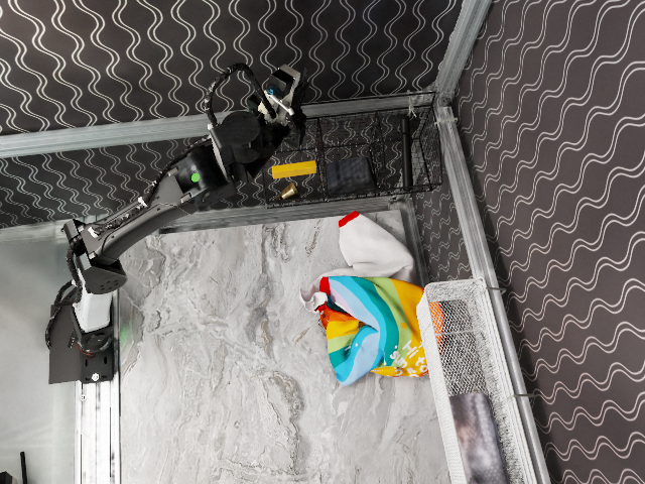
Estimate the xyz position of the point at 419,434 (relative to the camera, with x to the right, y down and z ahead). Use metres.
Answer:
(0.213, 0.420, 1.267)

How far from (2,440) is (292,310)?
2.198 ft

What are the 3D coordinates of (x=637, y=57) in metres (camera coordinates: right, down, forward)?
(0.334, -0.195, 0.614)

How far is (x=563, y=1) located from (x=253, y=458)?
101.8cm

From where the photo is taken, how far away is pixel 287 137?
3.027ft

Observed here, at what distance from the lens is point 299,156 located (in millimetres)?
1295

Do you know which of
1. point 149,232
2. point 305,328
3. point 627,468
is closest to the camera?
point 627,468

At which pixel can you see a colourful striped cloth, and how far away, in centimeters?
[375, 325], 127.0 centimeters

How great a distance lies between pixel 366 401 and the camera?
1.287 m

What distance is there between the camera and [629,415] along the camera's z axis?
69.6 centimetres

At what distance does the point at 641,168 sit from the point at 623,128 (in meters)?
0.054

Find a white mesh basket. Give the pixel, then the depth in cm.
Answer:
(421, 310), 102.0 cm

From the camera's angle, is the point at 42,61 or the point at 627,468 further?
the point at 42,61

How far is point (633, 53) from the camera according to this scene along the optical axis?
2.033ft

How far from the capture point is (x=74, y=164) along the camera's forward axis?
1183 mm

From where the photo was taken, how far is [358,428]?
1265 millimetres

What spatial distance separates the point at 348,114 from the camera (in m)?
1.099

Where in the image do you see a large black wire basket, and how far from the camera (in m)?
[325, 199], 1.126 m

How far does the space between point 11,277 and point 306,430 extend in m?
0.768

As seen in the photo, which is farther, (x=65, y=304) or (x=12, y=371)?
(x=12, y=371)
